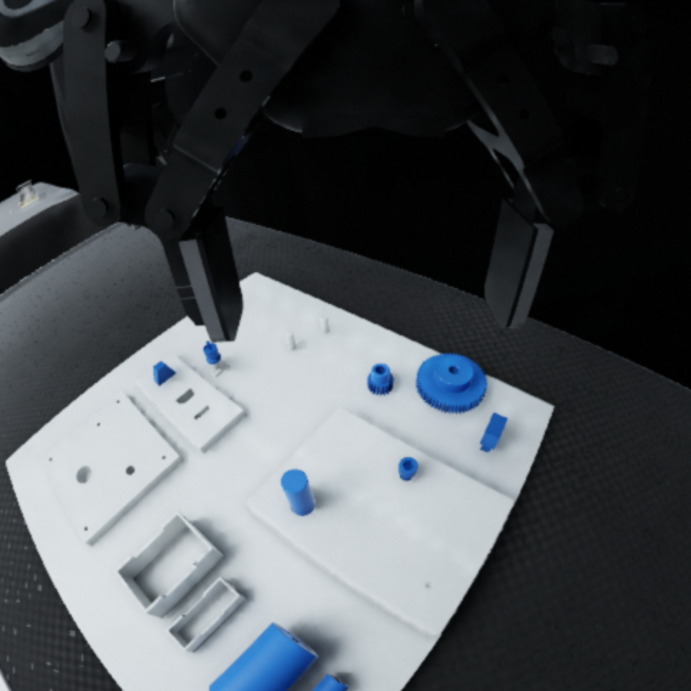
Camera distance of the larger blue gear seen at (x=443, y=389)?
297 mm.
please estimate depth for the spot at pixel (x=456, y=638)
169 mm.
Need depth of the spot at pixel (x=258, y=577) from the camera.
201 mm.
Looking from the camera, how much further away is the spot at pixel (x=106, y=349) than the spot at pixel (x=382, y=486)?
146 mm.
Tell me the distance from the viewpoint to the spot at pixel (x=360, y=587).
185 mm.
